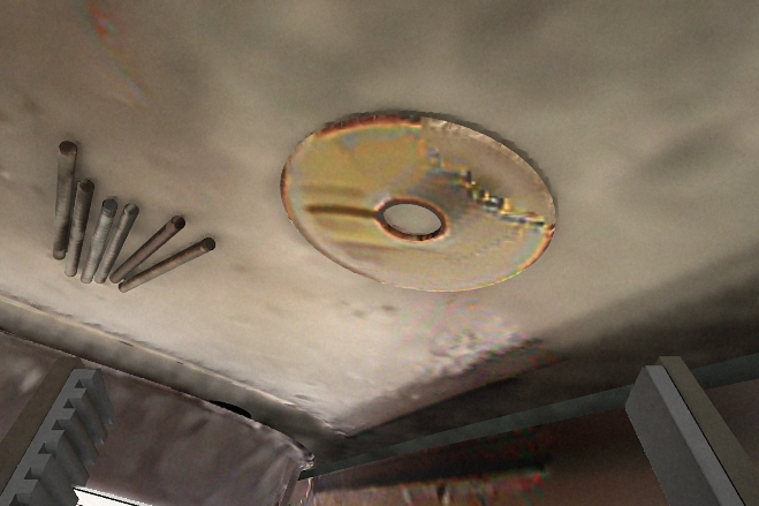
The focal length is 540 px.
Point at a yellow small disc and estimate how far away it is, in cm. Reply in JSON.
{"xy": [464, 196], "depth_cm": 12.7}
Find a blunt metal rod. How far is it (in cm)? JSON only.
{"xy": [70, 149], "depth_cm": 14.3}
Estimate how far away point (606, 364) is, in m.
0.192
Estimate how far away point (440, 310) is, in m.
0.183
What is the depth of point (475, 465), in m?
0.194
